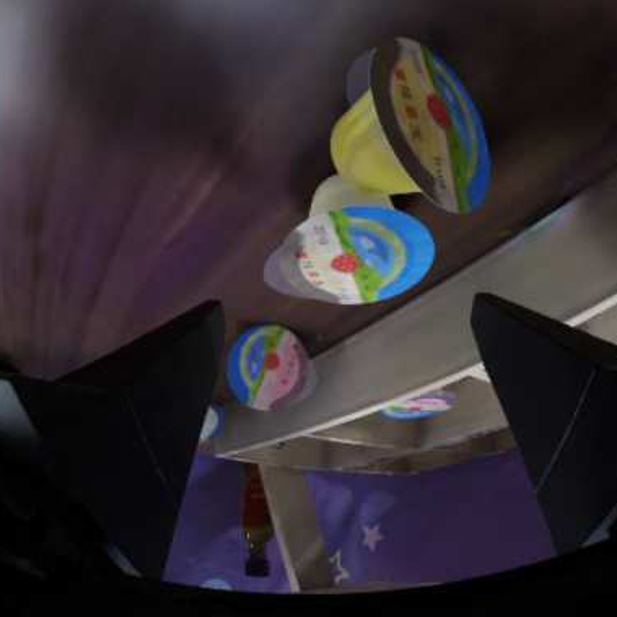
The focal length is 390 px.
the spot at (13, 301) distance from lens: 207 millimeters
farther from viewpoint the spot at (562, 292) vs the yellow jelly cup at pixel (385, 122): the spot at (562, 292)
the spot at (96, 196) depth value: 137 millimeters
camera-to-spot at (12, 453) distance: 42 millimeters
